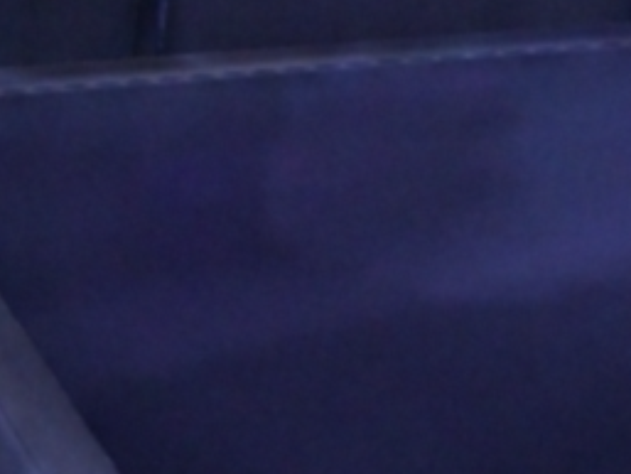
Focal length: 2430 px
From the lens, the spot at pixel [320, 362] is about 0.66 m away.
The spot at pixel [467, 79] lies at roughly 0.64 m from the camera.
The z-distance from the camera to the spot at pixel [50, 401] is 0.46 m.
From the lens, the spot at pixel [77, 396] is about 0.63 m away.
